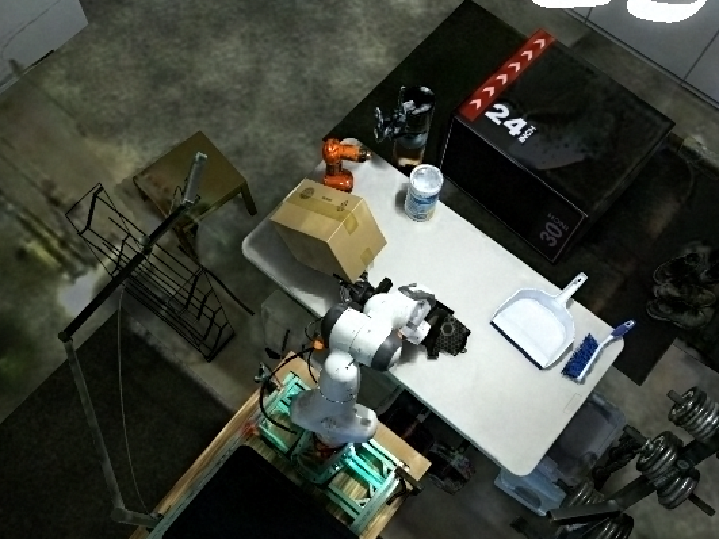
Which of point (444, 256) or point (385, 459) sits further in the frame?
point (444, 256)

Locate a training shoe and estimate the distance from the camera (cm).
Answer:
(707, 275), 337.0 cm

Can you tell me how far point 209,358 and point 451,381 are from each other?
1.306 m

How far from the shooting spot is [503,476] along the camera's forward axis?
9.441ft

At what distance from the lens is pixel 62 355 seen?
3.186 metres

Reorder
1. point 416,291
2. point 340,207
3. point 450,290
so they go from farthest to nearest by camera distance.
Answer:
point 450,290 → point 340,207 → point 416,291

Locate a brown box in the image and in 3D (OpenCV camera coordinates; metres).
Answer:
[344, 226], at (-0.045, -0.129, 2.198)

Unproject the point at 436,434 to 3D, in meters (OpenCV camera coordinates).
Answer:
(0.334, 0.713, 3.125)

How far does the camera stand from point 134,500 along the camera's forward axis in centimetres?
295.4

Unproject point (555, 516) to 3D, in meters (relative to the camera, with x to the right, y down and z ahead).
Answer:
(0.473, 0.596, 1.743)

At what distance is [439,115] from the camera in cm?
374.7

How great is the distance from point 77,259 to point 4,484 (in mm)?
1040

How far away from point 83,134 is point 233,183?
950mm

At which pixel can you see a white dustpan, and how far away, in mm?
(527, 329), 2412 mm

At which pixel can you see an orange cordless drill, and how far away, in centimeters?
[331,153], 236.4 centimeters

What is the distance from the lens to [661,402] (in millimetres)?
3223

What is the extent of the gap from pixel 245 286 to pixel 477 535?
1488mm

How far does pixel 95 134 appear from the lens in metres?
3.632

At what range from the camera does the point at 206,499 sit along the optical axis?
6.979 ft

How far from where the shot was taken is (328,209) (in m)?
2.248

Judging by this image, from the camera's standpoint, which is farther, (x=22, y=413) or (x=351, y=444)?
(x=22, y=413)

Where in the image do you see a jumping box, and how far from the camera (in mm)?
(520, 160), 3086 mm
